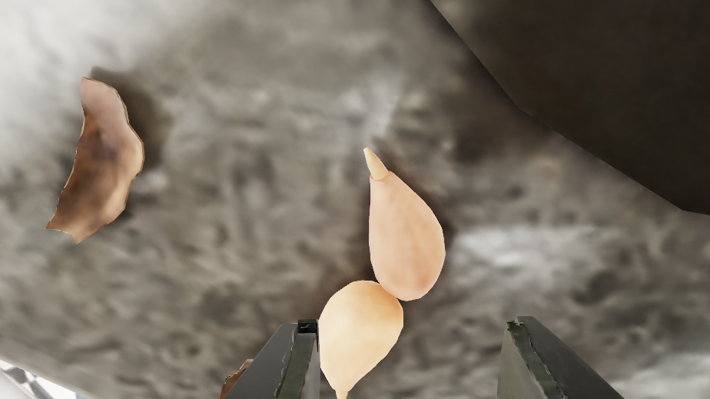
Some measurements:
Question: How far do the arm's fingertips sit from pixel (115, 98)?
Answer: Approximately 59 mm.

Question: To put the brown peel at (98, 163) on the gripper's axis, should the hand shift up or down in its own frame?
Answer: Up.

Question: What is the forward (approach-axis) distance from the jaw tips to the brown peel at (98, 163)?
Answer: Approximately 27 mm.

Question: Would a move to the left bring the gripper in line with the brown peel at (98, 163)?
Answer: Yes.

